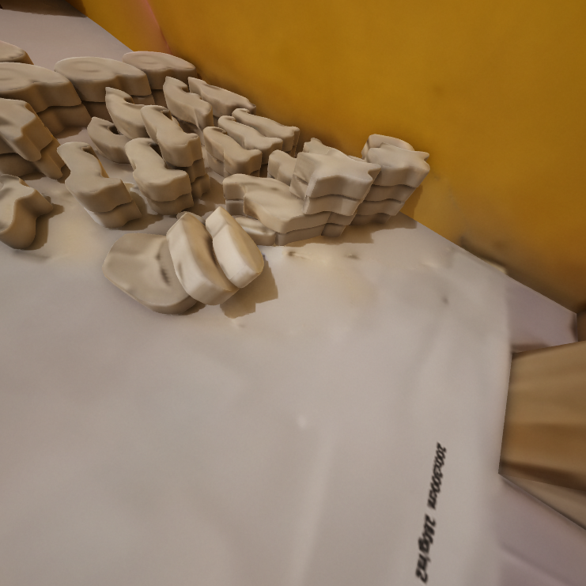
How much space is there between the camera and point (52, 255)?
16.7 cm

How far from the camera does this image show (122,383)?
138mm

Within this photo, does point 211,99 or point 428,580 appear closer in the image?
point 428,580

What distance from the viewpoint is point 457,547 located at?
0.138 metres

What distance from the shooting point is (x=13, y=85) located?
193mm

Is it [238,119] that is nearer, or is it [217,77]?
[238,119]

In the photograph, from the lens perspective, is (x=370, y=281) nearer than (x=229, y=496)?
No

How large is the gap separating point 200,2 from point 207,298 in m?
0.365

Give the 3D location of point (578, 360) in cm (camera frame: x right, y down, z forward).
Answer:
(23.6, 5.7, 17.3)

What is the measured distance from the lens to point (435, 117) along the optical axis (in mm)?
226

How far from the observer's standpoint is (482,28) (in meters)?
0.181

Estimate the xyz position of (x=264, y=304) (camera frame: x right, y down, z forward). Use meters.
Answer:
(-0.027, 0.011, 0.190)

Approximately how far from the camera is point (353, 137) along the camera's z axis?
270 mm

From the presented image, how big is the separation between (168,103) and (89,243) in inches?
7.89

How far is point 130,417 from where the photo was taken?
0.429ft

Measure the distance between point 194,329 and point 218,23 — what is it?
0.366 metres

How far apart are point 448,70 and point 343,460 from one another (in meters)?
0.353
